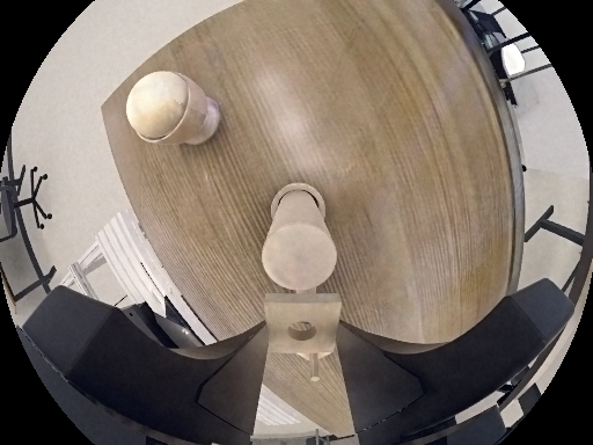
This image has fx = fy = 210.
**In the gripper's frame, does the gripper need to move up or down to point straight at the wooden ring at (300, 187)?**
up

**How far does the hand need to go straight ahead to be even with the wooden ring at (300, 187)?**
6.2cm

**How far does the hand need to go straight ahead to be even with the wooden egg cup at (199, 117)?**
4.7cm

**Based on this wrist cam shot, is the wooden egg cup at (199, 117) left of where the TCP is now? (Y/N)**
Y

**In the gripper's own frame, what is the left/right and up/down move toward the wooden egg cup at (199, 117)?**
left: 6.3cm, up: 12.1cm

